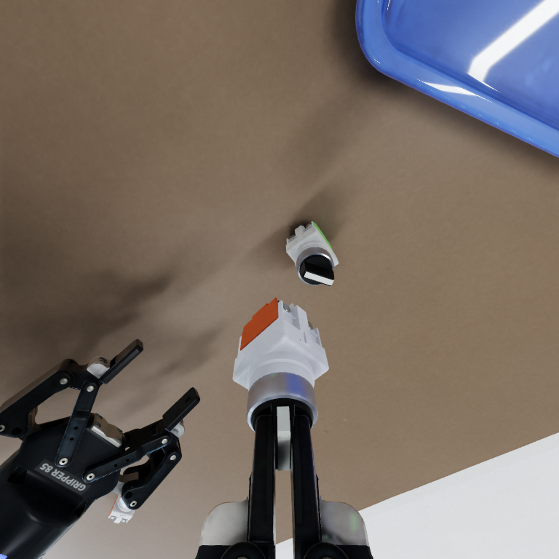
The white switch seen at (276, 370) sits 11.8 cm from the camera.
Between point (161, 28) and point (41, 292), the one closer to the camera is point (161, 28).
The distance separating the white switch seen at (276, 370) and point (264, 358) is roughly 0.9 cm.
Going straight from point (100, 479) to point (161, 28) covers 34.4 cm.
Point (451, 130) and point (478, 17) are 6.6 cm apart.
As far as I can tell, point (151, 426) is 28.0 cm from the camera.
